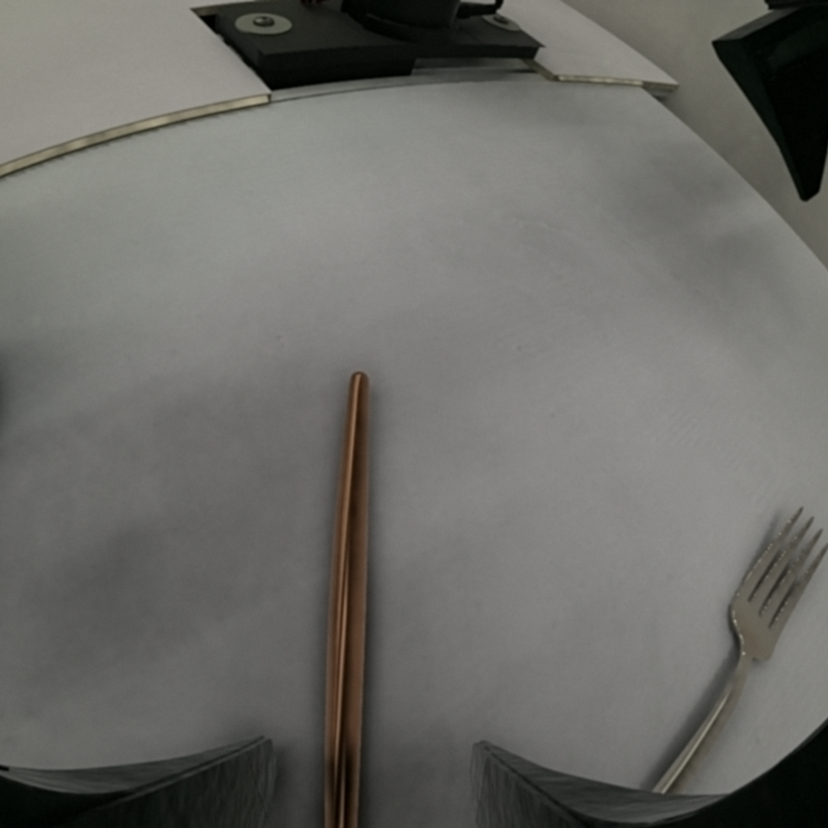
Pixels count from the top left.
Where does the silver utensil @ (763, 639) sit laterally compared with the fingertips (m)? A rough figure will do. 0.13 to the right
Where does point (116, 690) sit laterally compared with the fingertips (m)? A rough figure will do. 0.06 to the left
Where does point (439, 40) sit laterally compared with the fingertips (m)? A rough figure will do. 0.03 to the right
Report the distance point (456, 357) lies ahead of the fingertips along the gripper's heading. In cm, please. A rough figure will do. 10
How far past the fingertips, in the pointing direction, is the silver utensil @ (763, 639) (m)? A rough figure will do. 0.05
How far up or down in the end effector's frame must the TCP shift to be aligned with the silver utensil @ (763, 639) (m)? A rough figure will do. 0.03 down
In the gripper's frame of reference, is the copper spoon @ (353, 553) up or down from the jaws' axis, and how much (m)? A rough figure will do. 0.02 up
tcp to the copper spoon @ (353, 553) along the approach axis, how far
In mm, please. 38
